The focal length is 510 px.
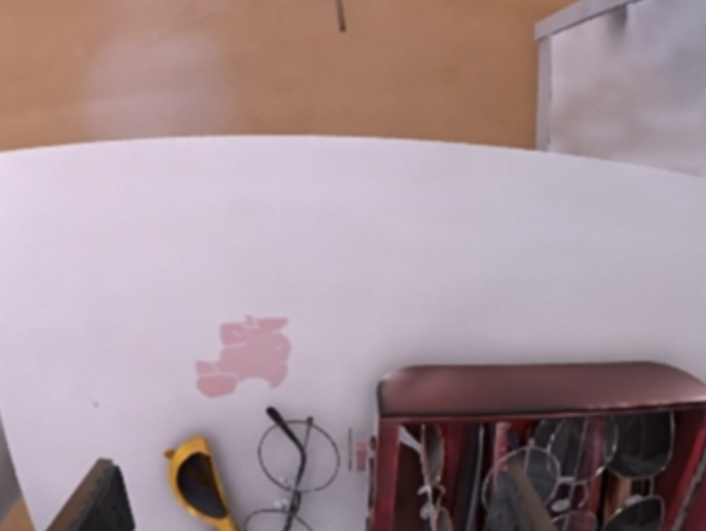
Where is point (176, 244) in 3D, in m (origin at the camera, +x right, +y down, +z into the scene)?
(-0.102, -0.013, 0.285)

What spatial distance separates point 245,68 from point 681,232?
2.802 ft

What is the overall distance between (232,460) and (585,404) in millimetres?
228

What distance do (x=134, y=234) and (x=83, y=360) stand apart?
9.5cm

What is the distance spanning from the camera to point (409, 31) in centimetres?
92.9

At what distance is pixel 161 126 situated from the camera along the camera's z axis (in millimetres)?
961

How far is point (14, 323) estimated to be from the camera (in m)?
0.294

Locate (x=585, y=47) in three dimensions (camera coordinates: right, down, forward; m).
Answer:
(0.372, -0.357, 0.722)

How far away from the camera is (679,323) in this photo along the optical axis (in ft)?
1.002

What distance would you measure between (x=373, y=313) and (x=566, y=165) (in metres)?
0.144

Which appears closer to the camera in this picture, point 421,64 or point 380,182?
point 380,182

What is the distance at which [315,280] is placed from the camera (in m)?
0.293

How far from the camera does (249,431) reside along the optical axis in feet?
1.039

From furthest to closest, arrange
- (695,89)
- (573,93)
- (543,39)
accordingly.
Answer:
(543,39) → (573,93) → (695,89)

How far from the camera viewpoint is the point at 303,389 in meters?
0.310

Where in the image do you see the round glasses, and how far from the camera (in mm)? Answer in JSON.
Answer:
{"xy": [290, 443], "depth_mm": 306}

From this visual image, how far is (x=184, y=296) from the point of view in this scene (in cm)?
29.3

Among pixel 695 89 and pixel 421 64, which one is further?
pixel 421 64
